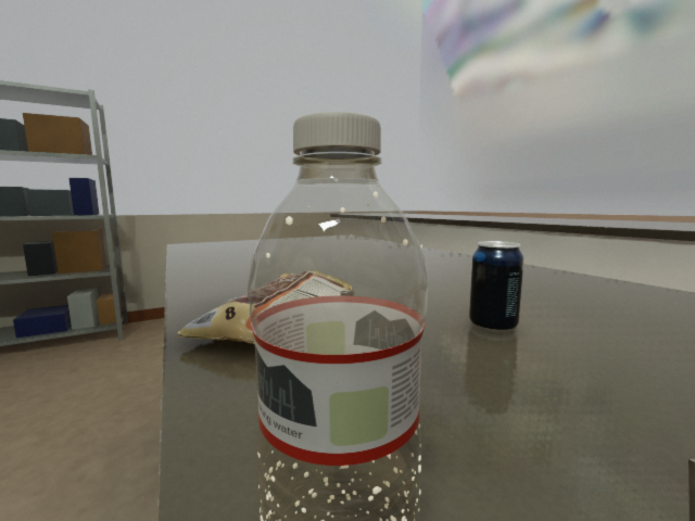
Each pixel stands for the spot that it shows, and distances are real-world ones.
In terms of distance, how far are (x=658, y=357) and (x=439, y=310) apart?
273mm

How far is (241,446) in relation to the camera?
250 millimetres

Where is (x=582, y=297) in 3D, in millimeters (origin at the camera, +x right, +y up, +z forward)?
(447, -71, 640)

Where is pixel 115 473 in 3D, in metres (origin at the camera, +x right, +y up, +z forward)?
(-0.891, -0.820, 1.293)

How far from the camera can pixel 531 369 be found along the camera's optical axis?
1.194ft

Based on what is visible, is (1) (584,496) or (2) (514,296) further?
(2) (514,296)

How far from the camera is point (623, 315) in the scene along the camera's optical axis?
1.770 ft

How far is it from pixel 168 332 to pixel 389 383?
46.3cm

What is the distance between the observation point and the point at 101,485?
4.062 feet

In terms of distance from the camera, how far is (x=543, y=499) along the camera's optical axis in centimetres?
20.4

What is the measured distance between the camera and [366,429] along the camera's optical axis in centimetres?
10.0

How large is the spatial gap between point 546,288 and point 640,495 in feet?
1.88

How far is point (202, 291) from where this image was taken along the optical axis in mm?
702

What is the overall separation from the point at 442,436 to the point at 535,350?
0.22m

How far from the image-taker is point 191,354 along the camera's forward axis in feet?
1.33

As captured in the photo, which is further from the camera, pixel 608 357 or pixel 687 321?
pixel 687 321

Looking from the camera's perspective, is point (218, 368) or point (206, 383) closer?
point (206, 383)
